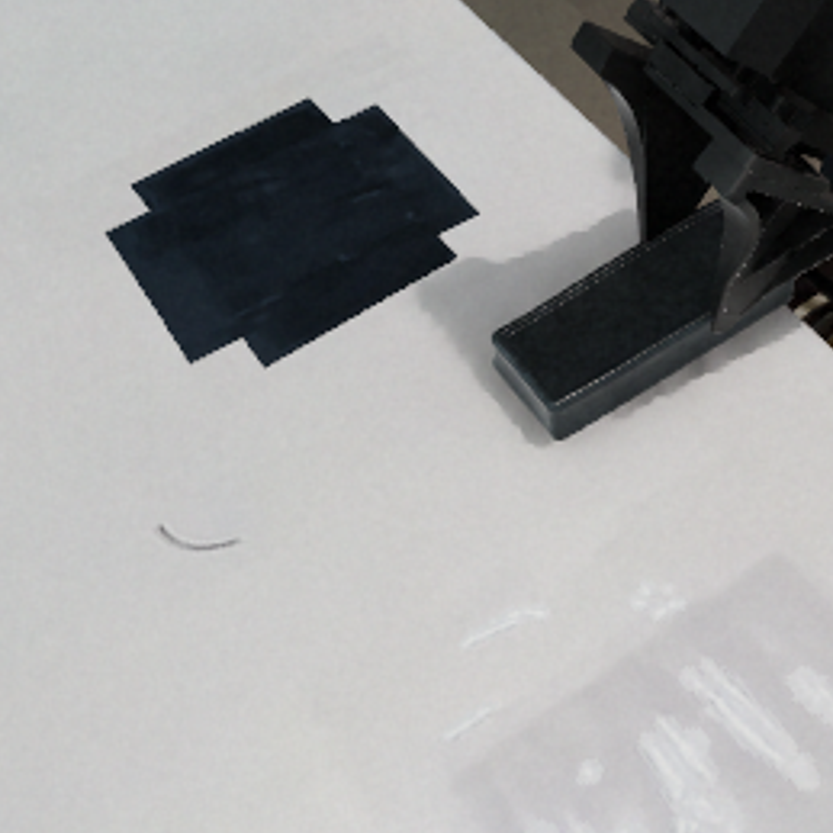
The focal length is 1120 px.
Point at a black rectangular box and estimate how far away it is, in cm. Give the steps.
Position in the image: (654, 310)
Endpoints: (606, 263), (673, 372)
Size in the image = √((673 − 606)² + (372 − 263)²) = 128 px
Real size ≈ 5.5 cm
Distance = focal length × real size ÷ size in the image = 1120 × 5.5 ÷ 128 = 48.1 cm
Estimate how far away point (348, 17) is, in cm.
62.3
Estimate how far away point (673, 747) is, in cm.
39.2
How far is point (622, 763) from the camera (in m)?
0.39
